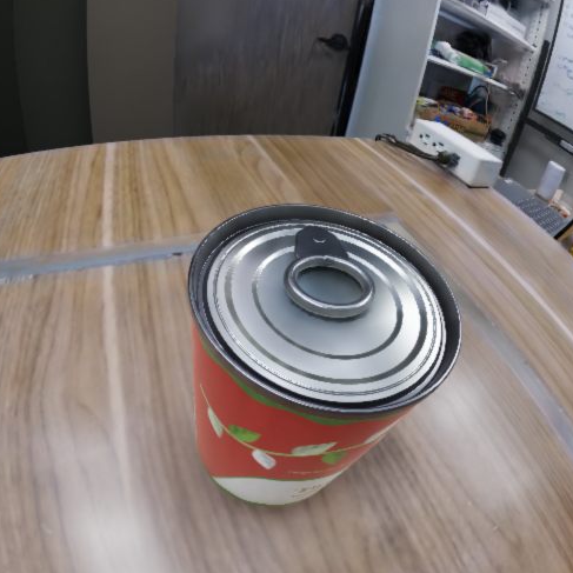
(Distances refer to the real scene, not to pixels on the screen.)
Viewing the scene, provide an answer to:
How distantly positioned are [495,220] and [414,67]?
1275 millimetres

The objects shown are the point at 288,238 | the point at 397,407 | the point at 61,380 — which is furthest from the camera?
the point at 61,380

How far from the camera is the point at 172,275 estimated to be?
0.704 feet

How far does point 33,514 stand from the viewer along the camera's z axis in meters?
0.097

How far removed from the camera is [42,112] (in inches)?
42.27

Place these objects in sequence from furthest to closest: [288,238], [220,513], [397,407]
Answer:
[220,513] → [288,238] → [397,407]

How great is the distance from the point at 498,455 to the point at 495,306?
0.132 meters

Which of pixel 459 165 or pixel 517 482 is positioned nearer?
pixel 517 482

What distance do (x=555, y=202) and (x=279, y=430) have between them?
100.2cm

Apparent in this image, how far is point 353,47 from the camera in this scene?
141.8cm

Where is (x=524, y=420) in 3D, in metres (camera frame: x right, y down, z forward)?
(0.152, 0.087, 0.177)

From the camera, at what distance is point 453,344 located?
0.247ft

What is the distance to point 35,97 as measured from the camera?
1013 mm

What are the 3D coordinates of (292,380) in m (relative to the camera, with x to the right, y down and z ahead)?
(0.001, 0.018, 0.064)

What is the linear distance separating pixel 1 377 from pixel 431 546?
0.226m

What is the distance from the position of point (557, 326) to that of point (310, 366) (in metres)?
0.299

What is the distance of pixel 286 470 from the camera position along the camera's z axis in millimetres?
84

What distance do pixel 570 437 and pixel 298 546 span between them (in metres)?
0.193

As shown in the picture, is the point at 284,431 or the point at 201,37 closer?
the point at 284,431

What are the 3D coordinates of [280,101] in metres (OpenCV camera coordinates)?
(-0.012, -0.869, 1.492)

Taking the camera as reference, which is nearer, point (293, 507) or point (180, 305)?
point (293, 507)

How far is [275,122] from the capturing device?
5.132 ft

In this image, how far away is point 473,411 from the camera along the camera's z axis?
17.9cm
